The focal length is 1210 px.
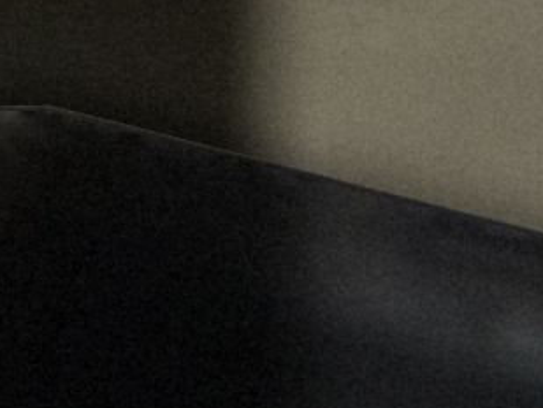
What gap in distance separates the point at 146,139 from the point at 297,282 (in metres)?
0.012

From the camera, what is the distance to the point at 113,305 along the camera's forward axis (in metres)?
0.069

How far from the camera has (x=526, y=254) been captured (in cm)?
6.8

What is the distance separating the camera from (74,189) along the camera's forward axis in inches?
2.73

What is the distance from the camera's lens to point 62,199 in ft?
0.228

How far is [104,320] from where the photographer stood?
0.069 metres

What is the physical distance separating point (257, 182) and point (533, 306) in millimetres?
17

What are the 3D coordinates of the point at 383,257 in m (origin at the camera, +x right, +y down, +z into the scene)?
(0.006, 0.003, 0.068)

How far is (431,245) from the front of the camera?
68mm

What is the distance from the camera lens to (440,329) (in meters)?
0.068

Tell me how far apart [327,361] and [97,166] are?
0.056ft

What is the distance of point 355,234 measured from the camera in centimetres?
6.9

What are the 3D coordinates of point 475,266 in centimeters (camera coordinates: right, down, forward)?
(1.2, 0.4, 6.8)

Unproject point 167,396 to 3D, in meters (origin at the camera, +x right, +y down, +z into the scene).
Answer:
(-0.006, 0.011, 0.069)

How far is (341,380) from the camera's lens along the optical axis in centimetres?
6.8
